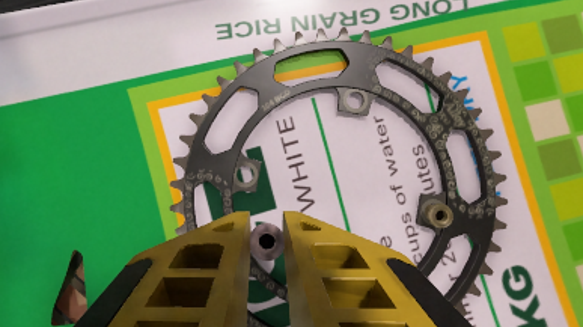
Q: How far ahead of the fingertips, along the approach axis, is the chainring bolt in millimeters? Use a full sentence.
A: Along the tool axis, the chainring bolt sits beyond the tool tip by 34 mm.
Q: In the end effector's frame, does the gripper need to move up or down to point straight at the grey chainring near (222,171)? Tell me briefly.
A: Move down.
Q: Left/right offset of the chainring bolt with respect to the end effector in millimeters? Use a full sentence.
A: Relative to the jaws, the side-to-side position of the chainring bolt is 84 mm to the right.
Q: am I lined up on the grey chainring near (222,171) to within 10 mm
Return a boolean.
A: false
